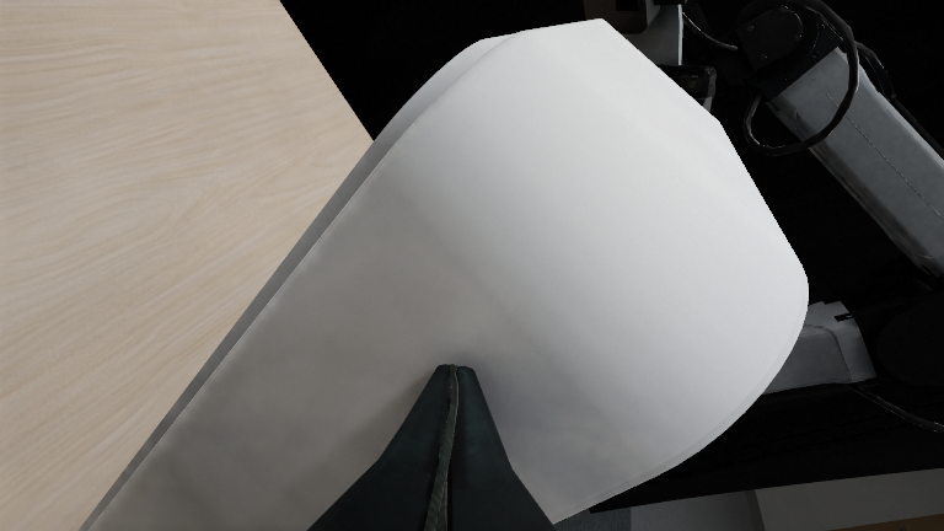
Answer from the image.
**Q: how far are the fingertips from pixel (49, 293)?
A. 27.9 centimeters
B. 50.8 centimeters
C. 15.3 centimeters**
A.

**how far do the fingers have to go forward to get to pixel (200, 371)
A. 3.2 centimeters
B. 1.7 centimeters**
A.

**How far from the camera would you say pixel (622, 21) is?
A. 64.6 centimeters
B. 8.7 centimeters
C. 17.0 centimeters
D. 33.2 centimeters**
D.

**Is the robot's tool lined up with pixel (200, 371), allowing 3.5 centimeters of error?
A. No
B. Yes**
A.

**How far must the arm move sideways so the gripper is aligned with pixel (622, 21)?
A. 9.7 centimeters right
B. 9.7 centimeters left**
A.

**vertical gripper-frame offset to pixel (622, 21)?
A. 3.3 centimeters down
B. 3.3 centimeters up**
B.

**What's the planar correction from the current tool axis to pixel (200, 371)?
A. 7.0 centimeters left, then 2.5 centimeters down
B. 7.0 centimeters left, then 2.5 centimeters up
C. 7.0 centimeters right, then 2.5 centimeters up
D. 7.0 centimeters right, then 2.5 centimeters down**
A.

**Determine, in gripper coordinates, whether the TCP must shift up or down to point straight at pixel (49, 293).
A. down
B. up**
A.

